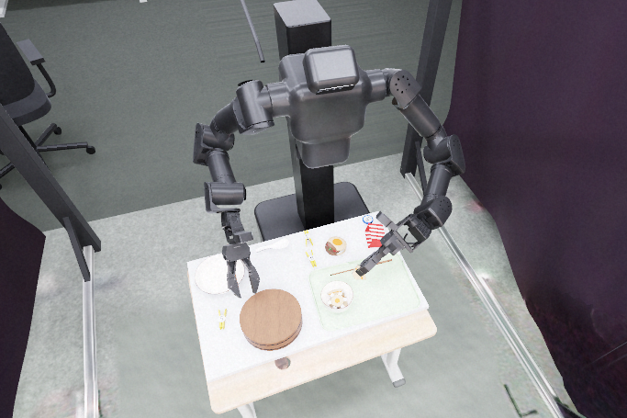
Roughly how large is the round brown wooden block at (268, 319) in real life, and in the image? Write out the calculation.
True size ≈ 21.1 cm
Endpoints: (239, 319), (302, 319)
Size in the image = 302 − 239 = 63 px
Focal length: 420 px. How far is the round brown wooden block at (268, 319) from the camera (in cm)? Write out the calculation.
Depth = focal length × true size ÷ size in the image = 420 × 21.1 ÷ 63 = 140.7 cm
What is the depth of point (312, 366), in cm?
139.1
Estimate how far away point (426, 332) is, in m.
1.478
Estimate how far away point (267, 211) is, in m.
2.182
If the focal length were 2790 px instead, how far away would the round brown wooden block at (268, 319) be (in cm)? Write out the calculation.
Depth = focal length × true size ÷ size in the image = 2790 × 21.1 ÷ 63 = 934.4 cm
